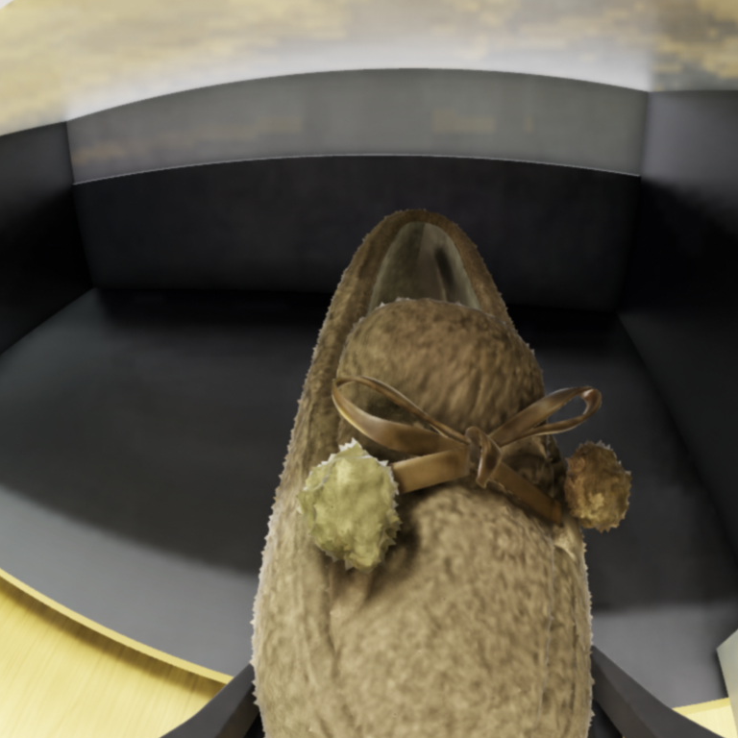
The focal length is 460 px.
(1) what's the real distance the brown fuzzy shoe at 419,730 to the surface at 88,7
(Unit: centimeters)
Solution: around 15.6cm
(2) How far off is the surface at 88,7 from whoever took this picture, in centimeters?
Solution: around 6.3cm
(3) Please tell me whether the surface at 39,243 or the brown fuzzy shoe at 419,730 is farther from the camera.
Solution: the surface at 39,243
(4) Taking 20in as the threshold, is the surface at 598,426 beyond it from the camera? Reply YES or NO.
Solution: NO
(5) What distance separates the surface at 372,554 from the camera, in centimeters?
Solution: around 6.8cm
